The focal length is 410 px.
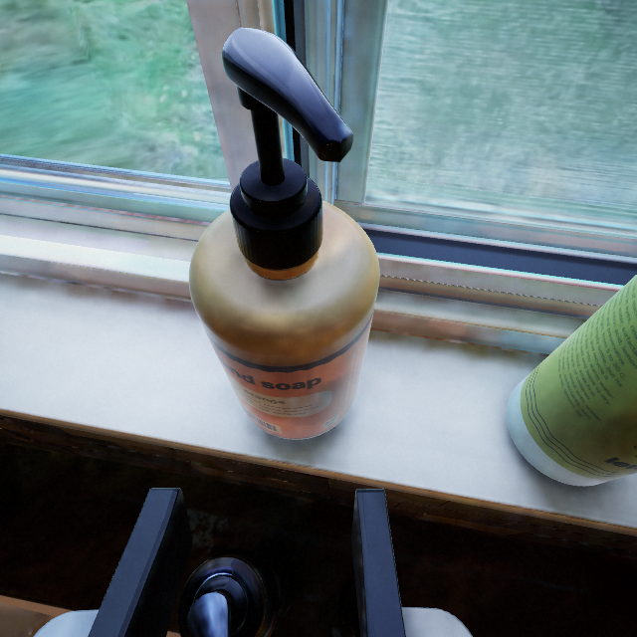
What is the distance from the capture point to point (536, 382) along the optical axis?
0.653 feet

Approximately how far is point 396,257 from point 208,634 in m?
0.21

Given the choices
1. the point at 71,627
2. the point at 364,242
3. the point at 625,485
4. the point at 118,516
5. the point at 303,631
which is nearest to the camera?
the point at 71,627

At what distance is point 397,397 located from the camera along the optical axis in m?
0.24

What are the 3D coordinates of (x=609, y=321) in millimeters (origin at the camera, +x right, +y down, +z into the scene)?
(105, 1, 149)

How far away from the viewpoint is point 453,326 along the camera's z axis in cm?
24.6

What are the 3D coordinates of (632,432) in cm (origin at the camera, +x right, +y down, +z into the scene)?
(11.5, 4.2, 15.1)

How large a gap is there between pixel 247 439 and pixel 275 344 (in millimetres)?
121

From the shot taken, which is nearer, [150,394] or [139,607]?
[139,607]

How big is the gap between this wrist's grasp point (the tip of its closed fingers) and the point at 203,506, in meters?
0.41

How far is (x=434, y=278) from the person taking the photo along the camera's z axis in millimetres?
244

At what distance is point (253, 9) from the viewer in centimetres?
14.0

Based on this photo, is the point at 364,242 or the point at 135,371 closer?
the point at 364,242

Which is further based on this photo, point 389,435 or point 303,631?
point 303,631

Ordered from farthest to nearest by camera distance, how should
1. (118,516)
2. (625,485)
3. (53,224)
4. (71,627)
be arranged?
(118,516)
(53,224)
(625,485)
(71,627)

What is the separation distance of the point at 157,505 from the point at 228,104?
0.503 ft

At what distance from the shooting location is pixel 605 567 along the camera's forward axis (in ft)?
1.42

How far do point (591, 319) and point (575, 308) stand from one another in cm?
8.9

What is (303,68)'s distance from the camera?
0.259 feet

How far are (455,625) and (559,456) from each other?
0.15m

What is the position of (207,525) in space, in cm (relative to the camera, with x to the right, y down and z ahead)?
(-12.2, 22.7, 45.3)

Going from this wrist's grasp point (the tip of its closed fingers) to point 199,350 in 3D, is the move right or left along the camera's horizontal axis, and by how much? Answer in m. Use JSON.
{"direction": "left", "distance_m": 0.062}

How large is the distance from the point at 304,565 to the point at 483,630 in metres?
0.18

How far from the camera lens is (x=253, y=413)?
19.7cm

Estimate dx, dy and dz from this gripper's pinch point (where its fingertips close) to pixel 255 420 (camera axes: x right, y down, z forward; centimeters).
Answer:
(-2.0, 0.2, 10.0)

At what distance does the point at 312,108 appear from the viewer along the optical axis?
7.4cm

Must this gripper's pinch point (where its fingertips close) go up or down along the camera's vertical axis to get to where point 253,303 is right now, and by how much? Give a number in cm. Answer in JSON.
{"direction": "up", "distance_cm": 5.4}
